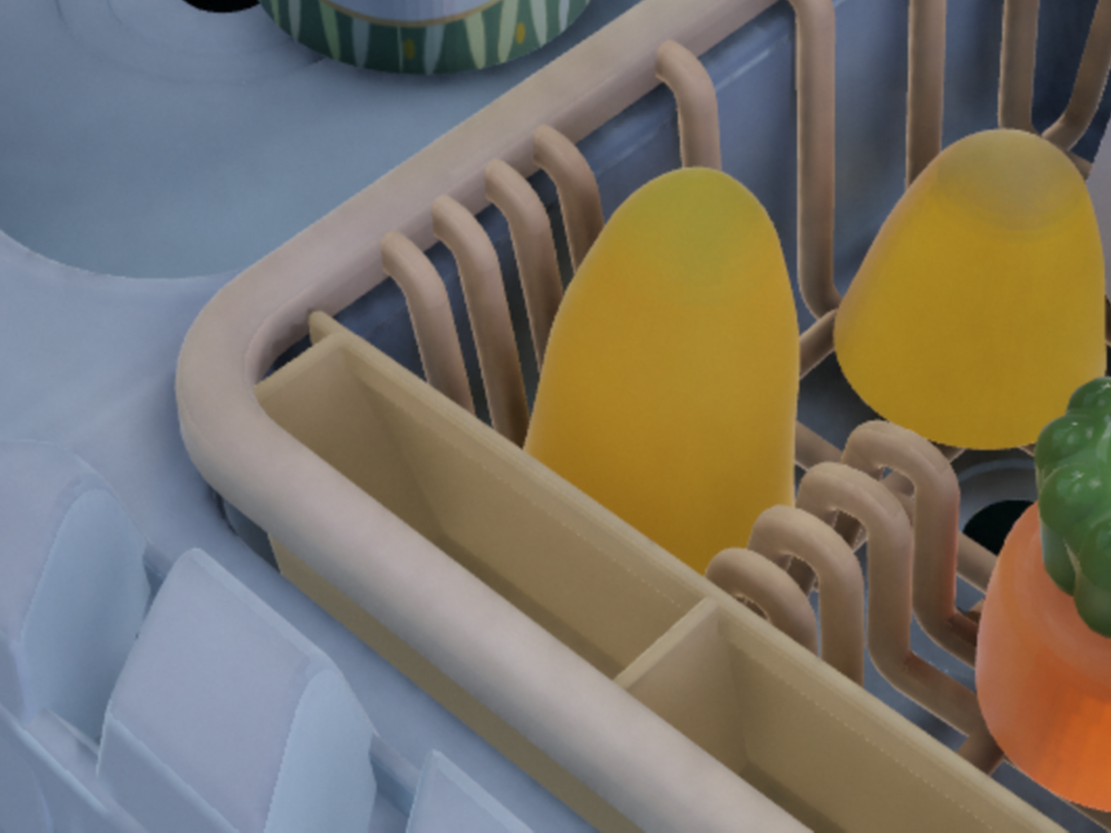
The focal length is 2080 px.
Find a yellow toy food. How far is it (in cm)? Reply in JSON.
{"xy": [1017, 222], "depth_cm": 27.0}
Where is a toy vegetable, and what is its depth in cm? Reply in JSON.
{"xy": [1074, 679], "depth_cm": 22.0}
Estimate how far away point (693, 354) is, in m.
0.232
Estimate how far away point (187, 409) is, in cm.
21.9
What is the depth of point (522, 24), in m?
0.349
